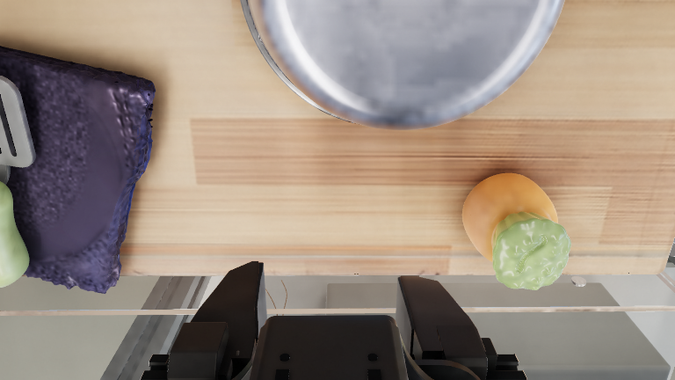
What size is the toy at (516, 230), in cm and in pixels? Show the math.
Physical size ≈ 5.1 cm
Endpoints: (483, 180), (552, 283)
Apparent size = √((552 − 483)² + (283 − 180)²) = 124 px
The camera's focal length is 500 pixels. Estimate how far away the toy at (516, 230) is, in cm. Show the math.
Distance = focal length × physical size / apparent size = 500 × 5.1 / 124 = 20.6 cm
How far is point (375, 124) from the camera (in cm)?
16.8
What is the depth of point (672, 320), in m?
0.661
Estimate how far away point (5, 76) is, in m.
0.192
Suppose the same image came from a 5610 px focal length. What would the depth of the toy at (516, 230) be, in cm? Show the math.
Distance = focal length × physical size / apparent size = 5610 × 5.1 / 124 = 230.7 cm
